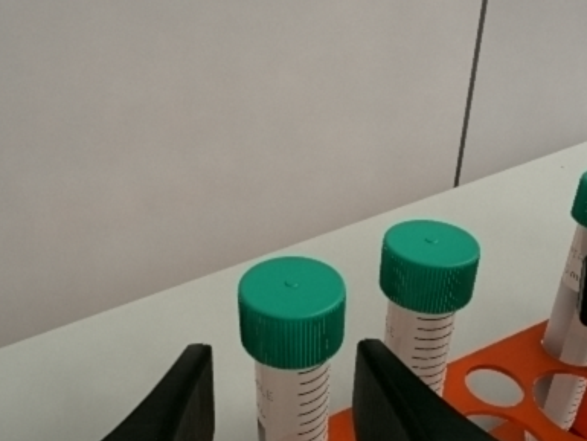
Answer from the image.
Operator: Work out how far the spot at (121,103) is from the camera's viewpoint. Roughly is fine. Reply in plain English.
Robot: The estimated depth of the spot at (121,103) from the camera is 27 centimeters.
Operator: Of the spot at (223,110) and the spot at (470,63), which lies nearer to the camera? Reply in plain English.
Robot: Comparing how far the spot at (223,110) and the spot at (470,63) are from the camera, the nearer is the spot at (223,110).
Operator: Estimate how far from the lens the spot at (195,264) is. Roughly is fine. Reply in plain English.
Robot: From where the picture was taken, the spot at (195,264) is about 34 centimeters away.
Operator: Given the spot at (567,312) and the spot at (429,264), return the one farther from the camera. Reply in plain English.
Robot: Of the spot at (567,312) and the spot at (429,264), the one farther from the camera is the spot at (567,312).
Operator: In this image, is the spot at (252,275) over 5 centimeters away from the camera? Yes or no?
Robot: Yes
